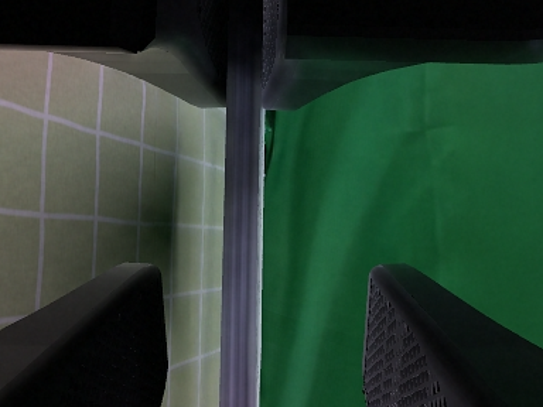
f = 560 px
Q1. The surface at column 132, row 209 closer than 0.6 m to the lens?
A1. yep

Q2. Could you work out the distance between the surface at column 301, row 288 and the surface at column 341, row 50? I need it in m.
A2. Close to 0.479 m.

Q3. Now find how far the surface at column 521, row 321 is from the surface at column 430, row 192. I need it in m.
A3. The distance is about 0.126 m.

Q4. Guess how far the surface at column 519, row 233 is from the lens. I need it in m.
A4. 0.448 m, roughly.

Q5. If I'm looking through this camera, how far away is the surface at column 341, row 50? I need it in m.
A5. The camera is 0.037 m from the surface at column 341, row 50.

